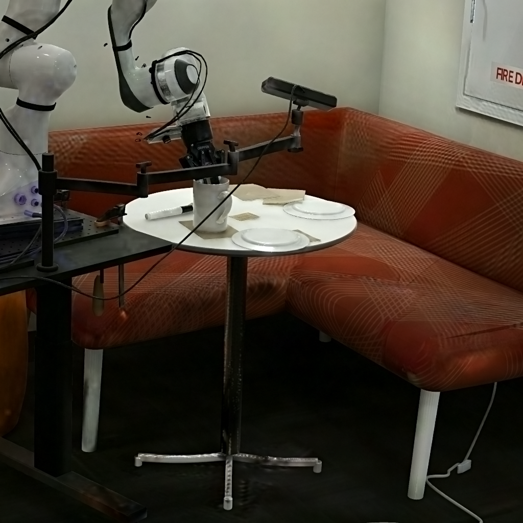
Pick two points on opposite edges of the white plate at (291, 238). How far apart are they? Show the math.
True span ≈ 18.8 cm
Opposite edges: (231, 240), (309, 240)
Span in the image = 309 − 231 = 78 px
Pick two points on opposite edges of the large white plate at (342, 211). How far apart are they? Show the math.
True span ≈ 18.8 cm
Opposite edges: (283, 207), (354, 212)
Span in the image = √((354 − 283)² + (212 − 207)²) = 71 px
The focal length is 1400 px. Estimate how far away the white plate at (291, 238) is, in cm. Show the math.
Depth = focal length × true span ÷ span in the image = 1400 × 18.8 ÷ 78 = 337.4 cm
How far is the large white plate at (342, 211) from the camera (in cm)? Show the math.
Depth = focal length × true span ÷ span in the image = 1400 × 18.8 ÷ 71 = 370.7 cm
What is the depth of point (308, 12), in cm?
464.9
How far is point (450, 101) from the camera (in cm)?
455.2
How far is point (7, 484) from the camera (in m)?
3.655
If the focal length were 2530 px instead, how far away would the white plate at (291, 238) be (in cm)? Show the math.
Depth = focal length × true span ÷ span in the image = 2530 × 18.8 ÷ 78 = 609.8 cm
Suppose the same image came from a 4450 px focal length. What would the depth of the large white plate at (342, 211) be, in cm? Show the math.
Depth = focal length × true span ÷ span in the image = 4450 × 18.8 ÷ 71 = 1178.3 cm
